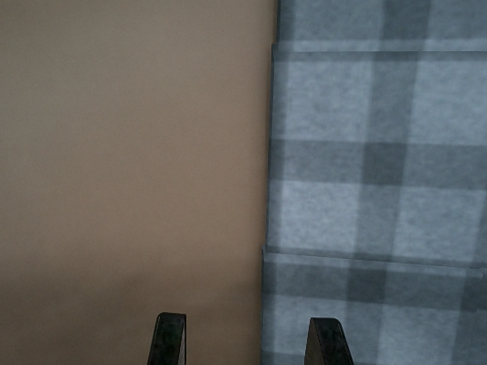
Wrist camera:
### how far is the hand from the spot at (476, 106) at the finger tips
Measure in m.
0.100

### As seen by the hand camera, should the hand move up or down to line up on the spot at (428, 94)?
up

### Quick check: fingertips to the spot at (414, 285), along the approach axis, how far in m?
0.030

### What is the remaining forward travel for the fingers to reach the spot at (428, 94) in m?
0.042

### Is the spot at (414, 285) left or right of the robot hand?
right

